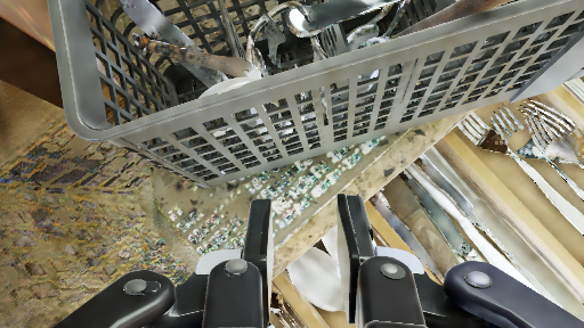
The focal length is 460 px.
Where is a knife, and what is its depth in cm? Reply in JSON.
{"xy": [428, 235], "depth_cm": 38.8}
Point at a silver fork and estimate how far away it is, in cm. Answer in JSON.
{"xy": [487, 140], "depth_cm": 41.0}
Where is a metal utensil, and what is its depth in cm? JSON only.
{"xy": [307, 22], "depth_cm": 21.2}
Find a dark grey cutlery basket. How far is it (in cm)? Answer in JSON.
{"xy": [549, 48], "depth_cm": 23.1}
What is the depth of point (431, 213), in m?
0.40
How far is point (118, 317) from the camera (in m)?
0.09
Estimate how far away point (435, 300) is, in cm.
10.5
